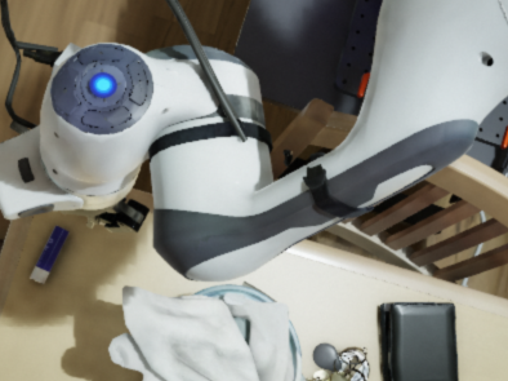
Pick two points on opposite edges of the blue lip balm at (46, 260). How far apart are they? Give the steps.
True size ≈ 6.7 cm
Edges: (36, 281), (62, 228)
Size in pixels = √((62 − 36)² + (281 − 228)²) = 59 px
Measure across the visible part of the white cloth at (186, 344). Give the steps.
True size ≈ 19.7 cm
Edges: (113, 339), (291, 352)
Size in pixels = √((291 − 113)² + (352 − 339)²) = 178 px
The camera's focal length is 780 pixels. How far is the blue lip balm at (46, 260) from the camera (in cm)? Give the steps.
Depth = focal length × true size / size in pixels = 780 × 6.7 / 59 = 88.6 cm
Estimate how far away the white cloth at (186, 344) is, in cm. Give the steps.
Depth = focal length × true size / size in pixels = 780 × 19.7 / 178 = 86.3 cm
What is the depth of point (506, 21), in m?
0.43
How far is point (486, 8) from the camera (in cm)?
43.5
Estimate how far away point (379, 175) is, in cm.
48.9
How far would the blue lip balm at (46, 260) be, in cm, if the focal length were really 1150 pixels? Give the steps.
Depth = focal length × true size / size in pixels = 1150 × 6.7 / 59 = 130.6 cm
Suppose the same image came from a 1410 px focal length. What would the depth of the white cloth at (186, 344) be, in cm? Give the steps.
Depth = focal length × true size / size in pixels = 1410 × 19.7 / 178 = 156.1 cm
